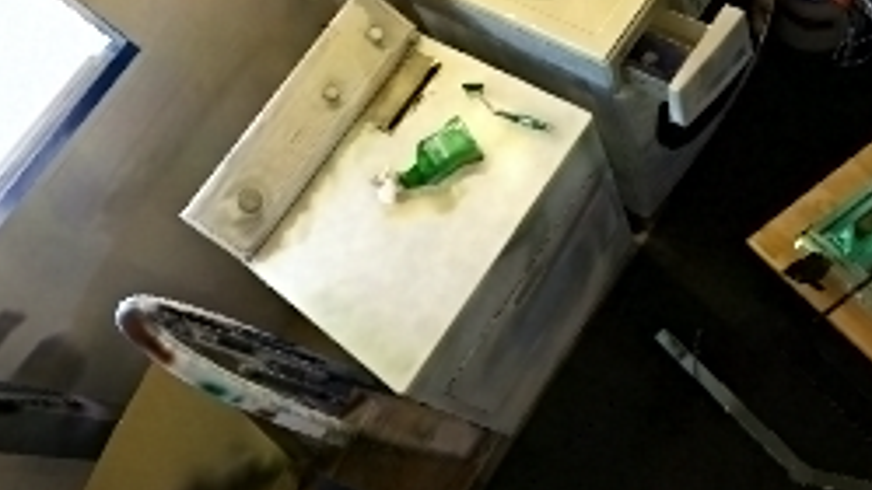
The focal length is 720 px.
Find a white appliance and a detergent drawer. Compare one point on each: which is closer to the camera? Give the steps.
White appliance: at (495, 369), depth ≈ 180.9 cm
Detergent drawer: at (709, 61), depth ≈ 145.6 cm
Comparison: 145.6 < 180.9
Closer to the camera: detergent drawer
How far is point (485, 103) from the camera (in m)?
1.669
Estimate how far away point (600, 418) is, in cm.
213.6
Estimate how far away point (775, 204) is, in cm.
221.8
